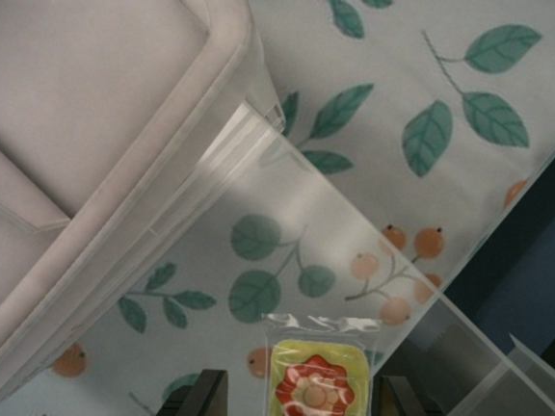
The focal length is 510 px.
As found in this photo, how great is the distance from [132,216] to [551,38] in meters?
0.286

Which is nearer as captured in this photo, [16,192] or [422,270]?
[16,192]

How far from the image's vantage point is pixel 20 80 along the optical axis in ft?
0.381

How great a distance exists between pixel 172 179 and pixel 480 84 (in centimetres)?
24.2

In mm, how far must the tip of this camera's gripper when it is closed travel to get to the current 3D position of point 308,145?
186

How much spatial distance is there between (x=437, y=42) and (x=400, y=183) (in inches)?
3.36

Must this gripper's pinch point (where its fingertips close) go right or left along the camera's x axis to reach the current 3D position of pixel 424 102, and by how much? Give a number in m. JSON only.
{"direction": "right", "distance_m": 0.080}

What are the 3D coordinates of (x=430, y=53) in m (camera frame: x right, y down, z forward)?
(0.090, -0.091, 0.296)

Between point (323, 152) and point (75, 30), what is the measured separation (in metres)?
0.203

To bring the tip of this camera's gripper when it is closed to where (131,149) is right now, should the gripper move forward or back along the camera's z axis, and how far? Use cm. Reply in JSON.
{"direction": "back", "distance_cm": 5.1}

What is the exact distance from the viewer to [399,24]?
0.968ft

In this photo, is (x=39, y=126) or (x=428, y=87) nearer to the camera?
(x=39, y=126)

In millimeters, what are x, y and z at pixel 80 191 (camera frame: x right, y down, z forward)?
(-45, -4, 117)

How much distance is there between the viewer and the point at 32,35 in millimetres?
115

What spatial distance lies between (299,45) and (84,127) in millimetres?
207

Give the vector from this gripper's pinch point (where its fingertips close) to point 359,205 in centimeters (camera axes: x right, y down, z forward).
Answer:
(4.3, -6.0, 16.1)

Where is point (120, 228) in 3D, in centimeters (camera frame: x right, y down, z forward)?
(-3.1, 0.4, 10.3)

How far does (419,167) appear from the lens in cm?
30.1

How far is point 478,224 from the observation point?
30.2 centimetres

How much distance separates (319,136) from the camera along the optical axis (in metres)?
0.303

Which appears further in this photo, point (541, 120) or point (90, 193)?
point (541, 120)

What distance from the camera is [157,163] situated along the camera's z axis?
93mm

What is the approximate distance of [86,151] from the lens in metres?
0.117

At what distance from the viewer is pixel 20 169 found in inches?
4.63

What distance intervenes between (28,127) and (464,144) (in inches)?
9.80
